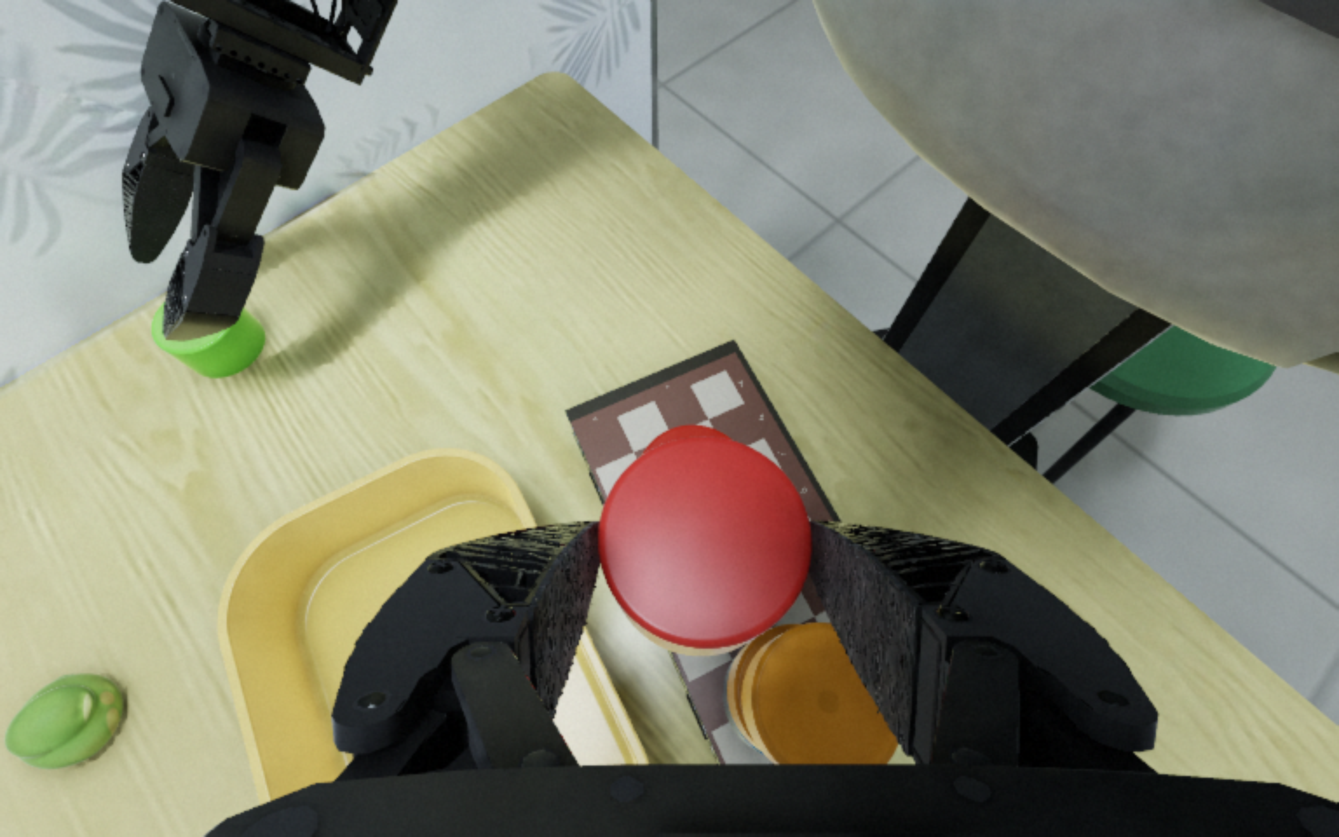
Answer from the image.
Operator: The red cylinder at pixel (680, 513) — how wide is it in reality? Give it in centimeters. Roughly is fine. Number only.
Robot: 5
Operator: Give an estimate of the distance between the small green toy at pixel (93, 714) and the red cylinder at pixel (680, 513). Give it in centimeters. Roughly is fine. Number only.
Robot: 38
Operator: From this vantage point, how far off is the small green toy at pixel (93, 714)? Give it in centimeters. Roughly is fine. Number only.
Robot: 34
